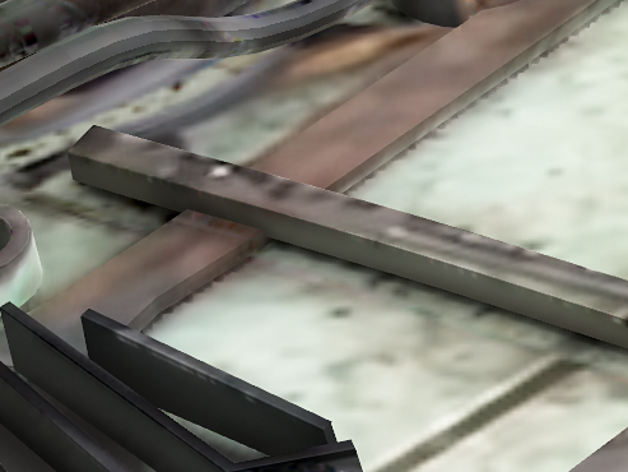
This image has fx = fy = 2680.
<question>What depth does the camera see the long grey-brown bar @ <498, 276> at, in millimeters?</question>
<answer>446 mm.</answer>
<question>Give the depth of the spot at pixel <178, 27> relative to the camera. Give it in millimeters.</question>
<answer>Looks like 467 mm.</answer>
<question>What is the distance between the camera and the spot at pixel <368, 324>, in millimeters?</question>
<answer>Maybe 454 mm.</answer>
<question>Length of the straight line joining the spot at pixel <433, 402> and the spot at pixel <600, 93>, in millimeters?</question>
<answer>Roughly 84 mm.</answer>
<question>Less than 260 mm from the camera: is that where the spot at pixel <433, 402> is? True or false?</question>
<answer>false</answer>
